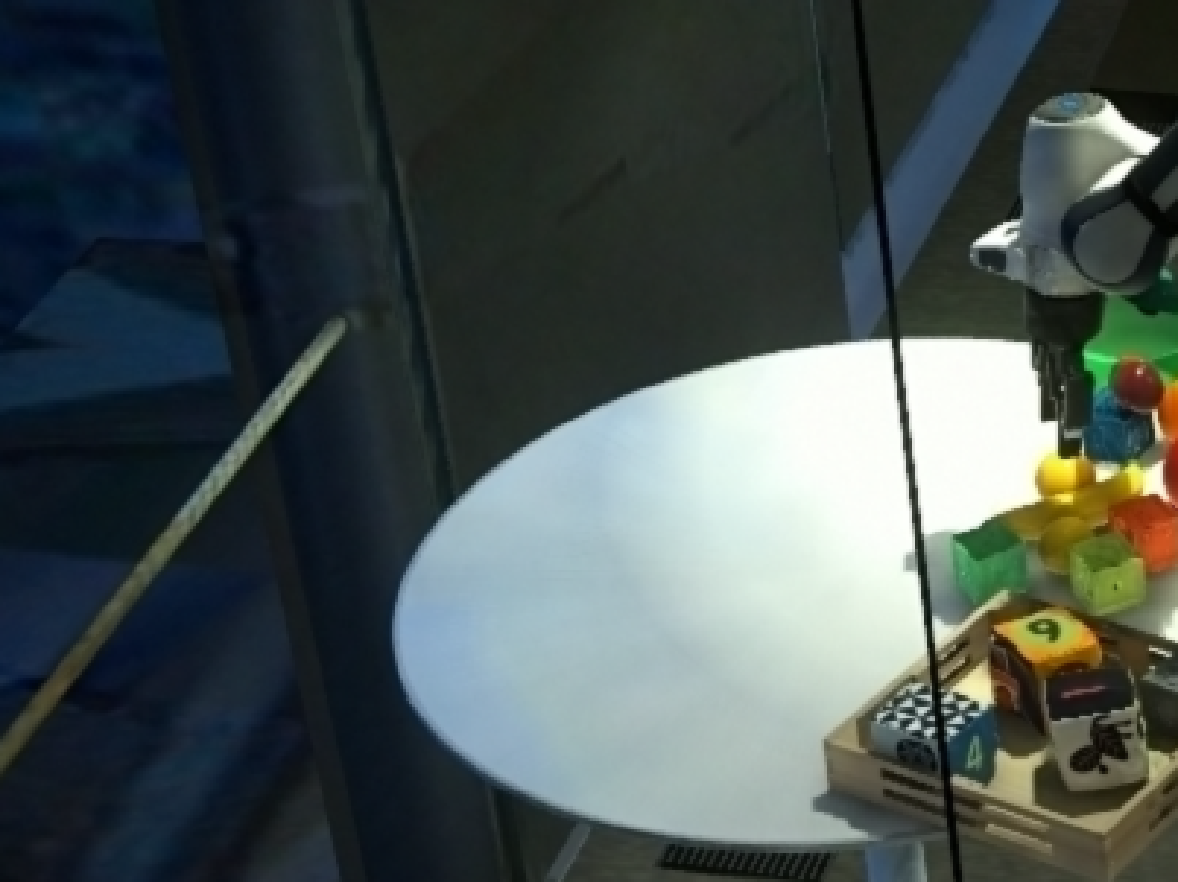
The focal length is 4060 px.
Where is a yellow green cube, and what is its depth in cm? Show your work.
Position in the image: (1109, 570)
Edges: (1097, 537), (1118, 610)
Span in pixels = √((1118 - 1097)² + (610 - 537)²) = 76 px
Real span ≈ 7.1 cm
Distance = focal length × real span / span in pixels = 4060 × 7.1 / 76 = 379.3 cm
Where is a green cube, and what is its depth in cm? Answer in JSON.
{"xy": [989, 559], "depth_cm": 382.6}
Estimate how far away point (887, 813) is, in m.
3.58
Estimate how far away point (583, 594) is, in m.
3.95
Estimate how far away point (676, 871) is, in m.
5.36
